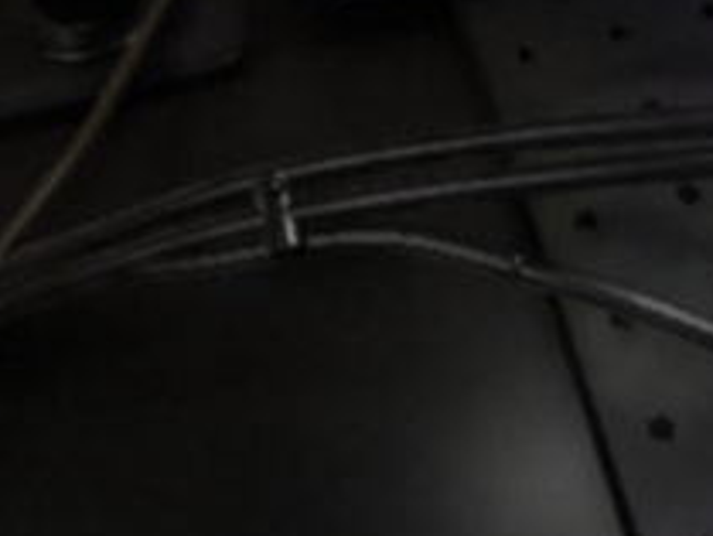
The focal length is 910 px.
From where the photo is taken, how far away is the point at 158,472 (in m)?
0.21

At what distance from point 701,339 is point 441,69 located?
5.12 inches

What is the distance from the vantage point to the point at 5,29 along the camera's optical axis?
0.27 meters

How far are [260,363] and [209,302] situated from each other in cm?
2.1

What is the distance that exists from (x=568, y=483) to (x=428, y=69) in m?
0.12

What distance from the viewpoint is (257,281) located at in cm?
22.7

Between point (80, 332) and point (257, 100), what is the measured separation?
0.07 metres

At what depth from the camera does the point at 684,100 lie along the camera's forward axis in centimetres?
21.5

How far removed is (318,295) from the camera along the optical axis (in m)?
0.22

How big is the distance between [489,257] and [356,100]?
0.352 ft

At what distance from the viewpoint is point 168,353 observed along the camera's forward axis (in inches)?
8.74

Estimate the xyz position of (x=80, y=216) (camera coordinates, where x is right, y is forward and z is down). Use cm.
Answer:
(-6.9, 24.3, -1.3)

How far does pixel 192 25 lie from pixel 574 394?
145 mm

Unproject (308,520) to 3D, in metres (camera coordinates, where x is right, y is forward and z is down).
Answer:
(-0.009, 0.199, 0.053)

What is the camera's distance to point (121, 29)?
25.5 cm

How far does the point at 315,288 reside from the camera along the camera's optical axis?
22.3 centimetres

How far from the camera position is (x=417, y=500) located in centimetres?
19.7

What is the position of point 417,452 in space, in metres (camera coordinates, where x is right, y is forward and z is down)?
(0.014, 0.201, 0.040)
